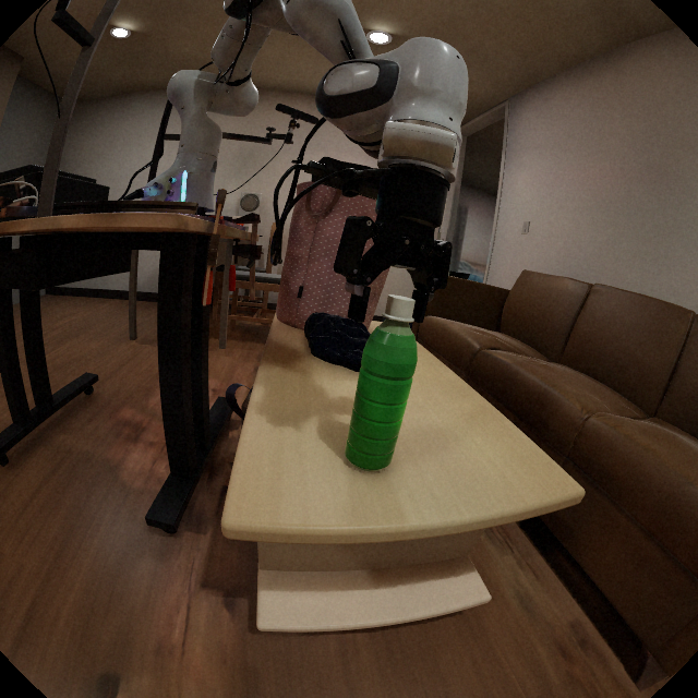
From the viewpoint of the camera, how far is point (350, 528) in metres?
0.28

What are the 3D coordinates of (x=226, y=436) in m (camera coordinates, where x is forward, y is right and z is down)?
(1.095, -0.458, 0.328)

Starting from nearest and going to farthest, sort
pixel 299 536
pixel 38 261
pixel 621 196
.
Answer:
pixel 299 536
pixel 38 261
pixel 621 196

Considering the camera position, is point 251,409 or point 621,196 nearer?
point 251,409

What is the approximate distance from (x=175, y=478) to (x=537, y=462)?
84.1 centimetres

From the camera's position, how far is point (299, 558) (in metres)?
0.49

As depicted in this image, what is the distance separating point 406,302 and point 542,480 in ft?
1.11

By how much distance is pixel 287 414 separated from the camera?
1.572 feet

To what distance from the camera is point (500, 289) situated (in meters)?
1.80

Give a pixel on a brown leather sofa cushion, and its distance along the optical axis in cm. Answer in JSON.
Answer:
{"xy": [504, 374], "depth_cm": 101.5}

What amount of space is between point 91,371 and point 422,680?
1848 millimetres

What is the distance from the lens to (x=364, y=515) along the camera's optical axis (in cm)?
30.1

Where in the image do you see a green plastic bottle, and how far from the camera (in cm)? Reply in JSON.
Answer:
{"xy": [385, 366], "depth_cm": 33.0}

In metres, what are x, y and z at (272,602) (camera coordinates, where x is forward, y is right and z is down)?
(0.425, -0.136, 0.448)

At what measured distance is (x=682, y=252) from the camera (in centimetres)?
78.8

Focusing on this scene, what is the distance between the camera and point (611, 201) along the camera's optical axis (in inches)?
45.88

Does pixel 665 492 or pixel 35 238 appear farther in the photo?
pixel 35 238

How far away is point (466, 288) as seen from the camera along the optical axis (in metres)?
1.75

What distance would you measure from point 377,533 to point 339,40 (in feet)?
2.16
